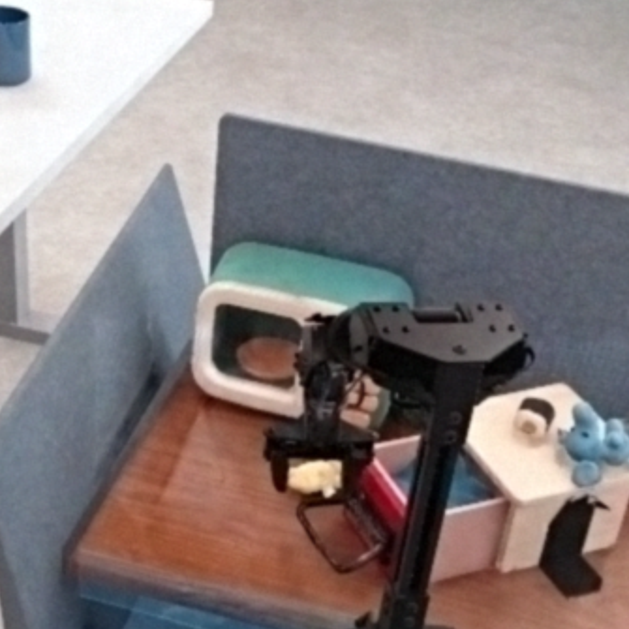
How far into the scene is the desk mug seen at (6,53), counting from the camera?
Answer: approx. 1.85 m
In this image, is the spot at pixel (306,308) over 0.91 m away from the camera? (Y/N)
Answer: Y
Next, the distance between the blue plush elephant toy seen at (586,427) and the desk mug seen at (6,53).
Answer: approx. 1.08 m
Work out how far the blue plush elephant toy seen at (586,427) is from the camera's viewpoint.
Answer: approx. 1.18 m
Please tell me the depth of the spot at pixel (470,590) as seen from the camera.
Answer: approx. 1.18 m
Given the spot at pixel (275,475) and the spot at pixel (53,139), return the one farther from the camera.
Answer: the spot at pixel (53,139)
From the camera's point of view, is the spot at pixel (532,410) or the spot at pixel (23,162) farther away?
Answer: the spot at pixel (23,162)
Camera-to-spot at pixel (258,177) range?
Answer: approx. 1.36 m
